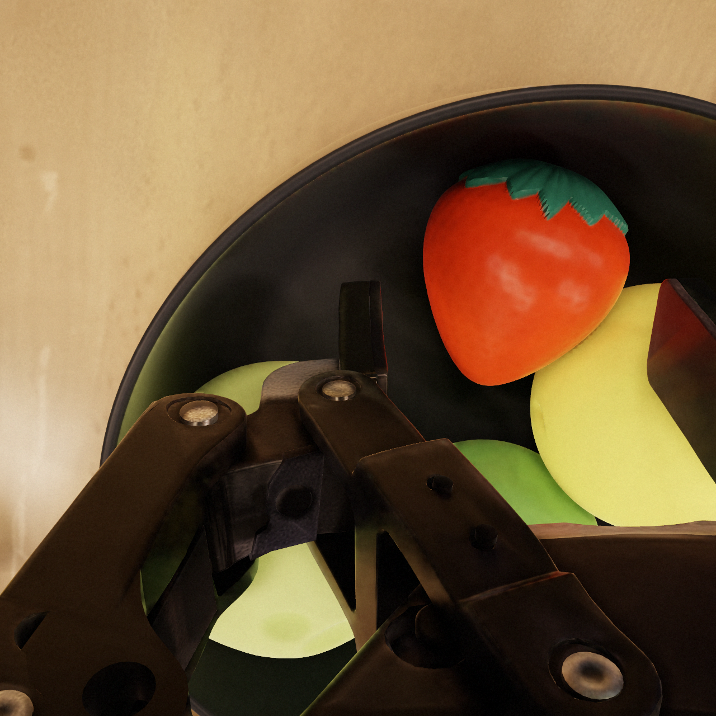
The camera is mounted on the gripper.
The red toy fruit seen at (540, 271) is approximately 4.5 centimetres in width.
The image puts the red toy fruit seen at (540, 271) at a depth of 16.9 centimetres.
